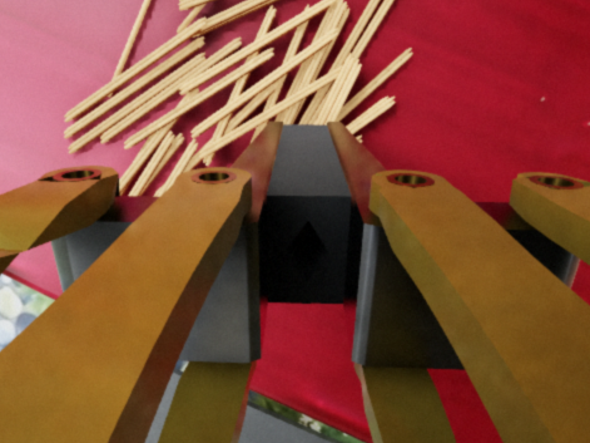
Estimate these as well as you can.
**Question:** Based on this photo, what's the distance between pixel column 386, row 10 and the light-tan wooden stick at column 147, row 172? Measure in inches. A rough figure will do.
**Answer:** 4 in

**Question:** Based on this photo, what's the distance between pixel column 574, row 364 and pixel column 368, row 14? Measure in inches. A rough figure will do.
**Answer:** 5 in

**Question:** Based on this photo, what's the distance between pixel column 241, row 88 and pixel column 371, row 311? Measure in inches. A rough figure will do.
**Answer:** 4 in

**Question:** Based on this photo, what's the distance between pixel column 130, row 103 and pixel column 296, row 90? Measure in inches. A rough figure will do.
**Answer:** 2 in

